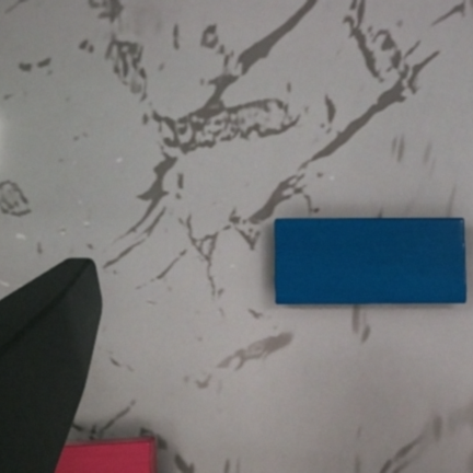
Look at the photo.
What forward advance puts the fingertips level with the blue domino at (303, 255), in cm?

about 4.0 cm

What forward advance puts the fingertips level with point (434, 119), in cm?

about 6.5 cm

aim check on the blue domino at (303, 255), tolerance 1 cm

nope

